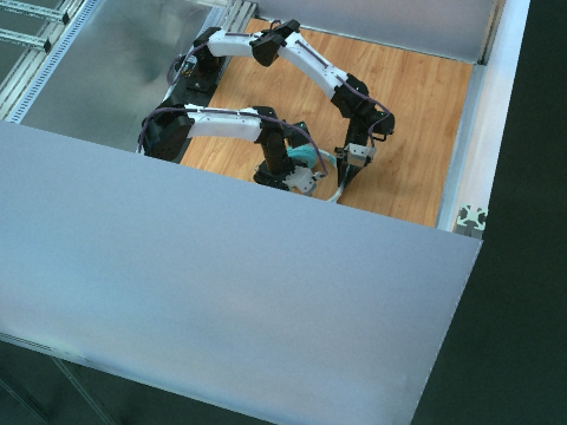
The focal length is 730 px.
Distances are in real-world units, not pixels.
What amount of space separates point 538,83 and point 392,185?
1.505 metres

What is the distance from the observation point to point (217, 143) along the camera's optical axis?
6.690 ft

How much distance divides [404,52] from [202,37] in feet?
2.016

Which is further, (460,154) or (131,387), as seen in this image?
(131,387)

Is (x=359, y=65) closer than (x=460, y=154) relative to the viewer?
No

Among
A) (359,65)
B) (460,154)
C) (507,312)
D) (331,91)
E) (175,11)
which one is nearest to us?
(331,91)

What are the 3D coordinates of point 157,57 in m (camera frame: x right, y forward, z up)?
(-0.379, 2.214, 0.469)

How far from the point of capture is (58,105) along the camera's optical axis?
212.4 centimetres

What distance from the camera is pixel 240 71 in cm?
218.0

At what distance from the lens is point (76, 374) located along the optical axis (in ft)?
6.303

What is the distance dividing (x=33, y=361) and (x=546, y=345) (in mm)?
1760

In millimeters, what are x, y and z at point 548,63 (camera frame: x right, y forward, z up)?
(1168, 3178, 658)

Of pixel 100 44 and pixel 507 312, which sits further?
pixel 507 312

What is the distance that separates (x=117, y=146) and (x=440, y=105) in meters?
0.920

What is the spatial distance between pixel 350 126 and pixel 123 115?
2.213ft

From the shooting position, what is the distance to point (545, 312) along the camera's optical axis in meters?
2.552

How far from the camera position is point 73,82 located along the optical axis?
2.171 m

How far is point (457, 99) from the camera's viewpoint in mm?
2097

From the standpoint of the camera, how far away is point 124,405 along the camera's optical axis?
7.968 feet

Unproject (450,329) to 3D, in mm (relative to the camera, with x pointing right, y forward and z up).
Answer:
(583, 2529, -410)

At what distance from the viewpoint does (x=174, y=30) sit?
2.274 metres

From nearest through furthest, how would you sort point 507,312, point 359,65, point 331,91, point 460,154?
point 331,91 < point 460,154 < point 359,65 < point 507,312

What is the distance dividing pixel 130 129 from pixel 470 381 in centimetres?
137.6
